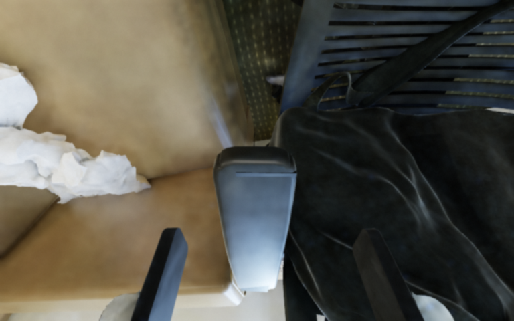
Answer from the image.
the black chair located at 256,225 depth estimate: 15.5 cm.
point 288,178 depth estimate: 12.7 cm.
point 130,81 depth estimate: 36.2 cm.
point 296,279 depth estimate: 25.3 cm.
required lateral move for point 296,279: Right.
the black chair located at 256,225 lateral offset from the jaws: Left by 0.7 cm.
point 288,178 L/R of the fingertips: Right.
gripper lateral delta to point 130,81: Left by 22.3 cm.
